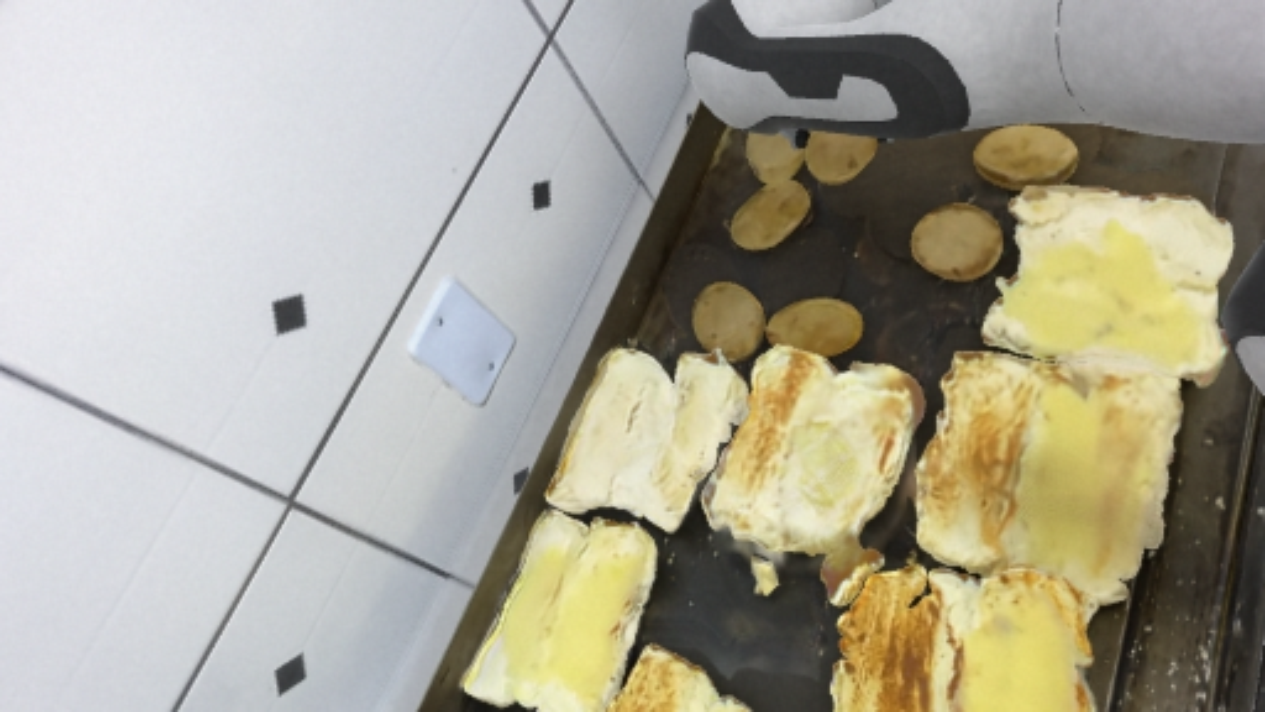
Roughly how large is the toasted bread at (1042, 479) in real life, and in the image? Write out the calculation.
Actual span ~ 16.3 cm
Endpoints: (1028, 570), (1060, 363)
Span in pixels = sqrt((1060 - 1028)**2 + (570 - 363)**2) = 209 px
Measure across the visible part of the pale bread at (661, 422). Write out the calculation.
Actual span ~ 15.9 cm
Endpoints: (620, 509), (694, 353)
Span in pixels = sqrt((694 - 620)**2 + (509 - 353)**2) = 173 px
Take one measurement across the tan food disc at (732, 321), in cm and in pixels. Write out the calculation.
Actual span ~ 7.4 cm
Endpoints: (691, 321), (765, 321)
Span in pixels = 765 - 691 = 74 px
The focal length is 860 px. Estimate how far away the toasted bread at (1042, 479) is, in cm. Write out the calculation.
Depth = focal length * actual span / span in pixels = 860 * 16.3 / 209 = 67.1 cm
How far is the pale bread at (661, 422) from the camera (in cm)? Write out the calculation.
Depth = focal length * actual span / span in pixels = 860 * 15.9 / 173 = 79.0 cm
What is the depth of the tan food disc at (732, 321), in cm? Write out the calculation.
Depth = focal length * actual span / span in pixels = 860 * 7.4 / 74 = 86.0 cm
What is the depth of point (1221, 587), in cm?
58.3
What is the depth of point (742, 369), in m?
0.81
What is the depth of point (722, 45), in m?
0.55
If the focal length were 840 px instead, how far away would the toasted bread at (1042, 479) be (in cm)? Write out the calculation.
Depth = focal length * actual span / span in pixels = 840 * 16.3 / 209 = 65.5 cm
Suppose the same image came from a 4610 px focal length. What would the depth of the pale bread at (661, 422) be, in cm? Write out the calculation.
Depth = focal length * actual span / span in pixels = 4610 * 15.9 / 173 = 423.7 cm
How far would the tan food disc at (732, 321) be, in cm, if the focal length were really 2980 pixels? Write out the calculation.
Depth = focal length * actual span / span in pixels = 2980 * 7.4 / 74 = 298.0 cm
